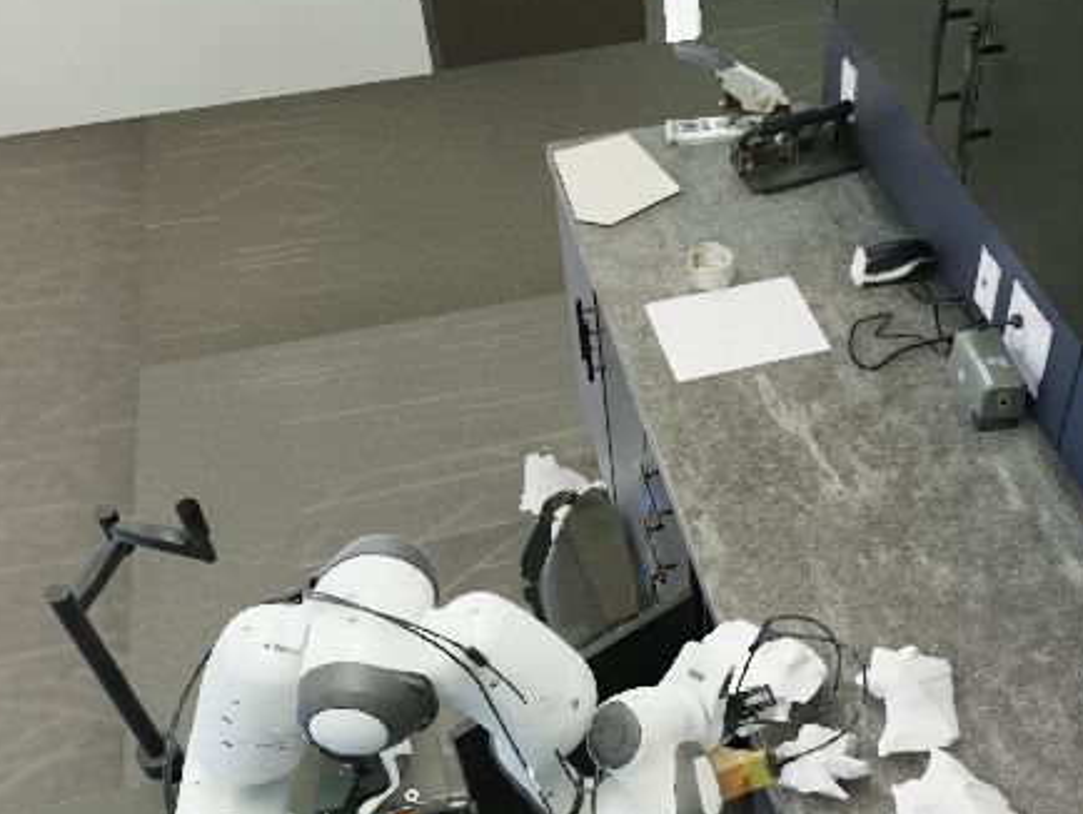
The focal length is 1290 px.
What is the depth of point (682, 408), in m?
2.18
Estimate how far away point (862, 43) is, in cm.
168.3
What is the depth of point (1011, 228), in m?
1.37
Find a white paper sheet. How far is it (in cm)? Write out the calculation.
Position in the image: (702, 335)
Edge pixels: (661, 343), (808, 311)
Size in pixels = √((808 - 661)² + (343 - 311)²) = 150 px
Physical size ≈ 27.9 cm
Depth = focal length × physical size / size in pixels = 1290 × 27.9 / 150 = 239.9 cm
